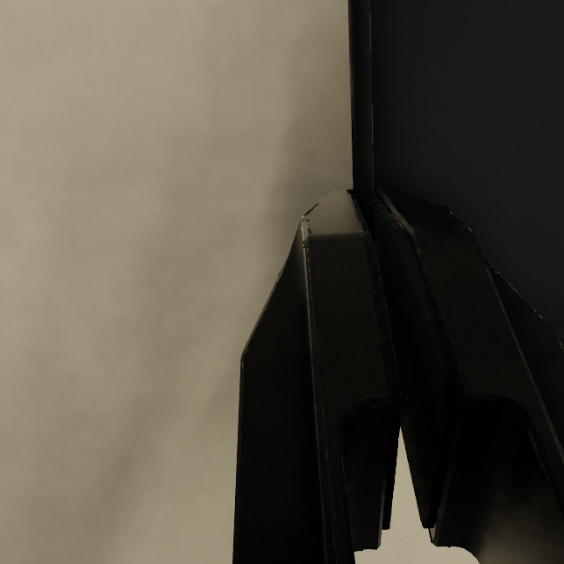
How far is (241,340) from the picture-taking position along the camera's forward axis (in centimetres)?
18.7

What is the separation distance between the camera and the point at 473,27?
0.10 m

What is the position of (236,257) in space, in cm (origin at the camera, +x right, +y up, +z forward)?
(-1.3, 0.7, 17.7)

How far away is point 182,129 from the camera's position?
0.16 metres

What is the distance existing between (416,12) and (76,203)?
10.0 centimetres

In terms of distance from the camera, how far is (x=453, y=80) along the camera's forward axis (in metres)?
0.10

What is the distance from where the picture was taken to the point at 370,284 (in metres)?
0.07

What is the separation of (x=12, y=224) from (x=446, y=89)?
0.375 feet

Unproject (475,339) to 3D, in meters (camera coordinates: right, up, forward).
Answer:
(0.019, -0.006, 0.063)

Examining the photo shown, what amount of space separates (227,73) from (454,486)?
12.1 cm

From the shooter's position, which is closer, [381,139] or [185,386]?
[381,139]

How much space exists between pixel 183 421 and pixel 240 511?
5.51 inches

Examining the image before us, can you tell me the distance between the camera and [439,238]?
75mm

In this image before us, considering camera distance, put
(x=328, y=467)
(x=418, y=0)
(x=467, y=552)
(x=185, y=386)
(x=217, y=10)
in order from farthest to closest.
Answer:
(x=467, y=552) > (x=185, y=386) > (x=217, y=10) > (x=418, y=0) > (x=328, y=467)

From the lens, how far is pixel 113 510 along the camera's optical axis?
0.664 feet

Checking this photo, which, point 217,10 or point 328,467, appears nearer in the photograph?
point 328,467

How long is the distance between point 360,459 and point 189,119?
0.12 metres

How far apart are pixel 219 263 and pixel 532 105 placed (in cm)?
9.6

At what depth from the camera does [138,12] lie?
5.90 inches

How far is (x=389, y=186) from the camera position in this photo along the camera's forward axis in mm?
108

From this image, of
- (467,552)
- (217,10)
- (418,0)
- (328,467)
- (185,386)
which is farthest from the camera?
(467,552)

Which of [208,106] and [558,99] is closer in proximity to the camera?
[558,99]

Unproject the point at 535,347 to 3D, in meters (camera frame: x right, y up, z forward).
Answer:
(0.028, -0.007, 0.070)
